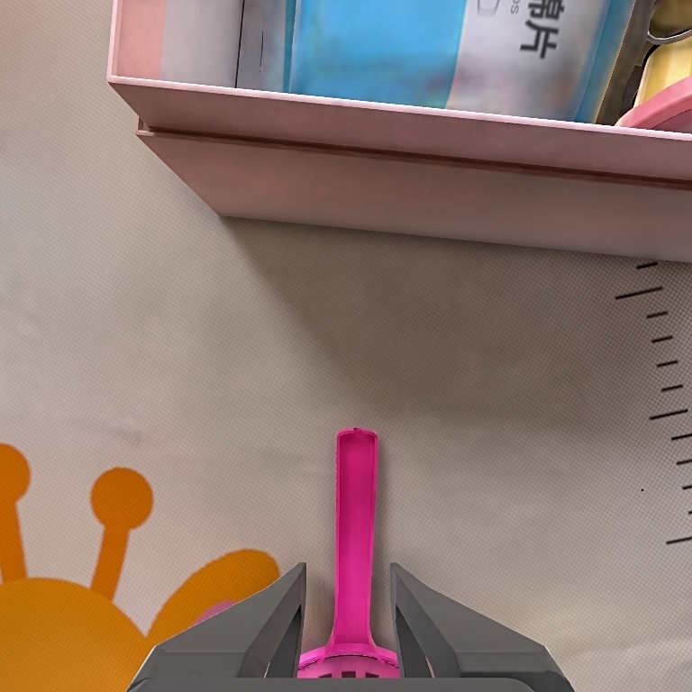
the pink toy strainer located at 352,546/the pink box located at 178,85 closer to camera = the pink box
the surface at 487,80 depth from viewpoint = 9.9 cm
the pink toy strainer located at 352,546 → the surface at 391,231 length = 12.4 cm
lens-to-surface at 391,231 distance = 13.8 cm
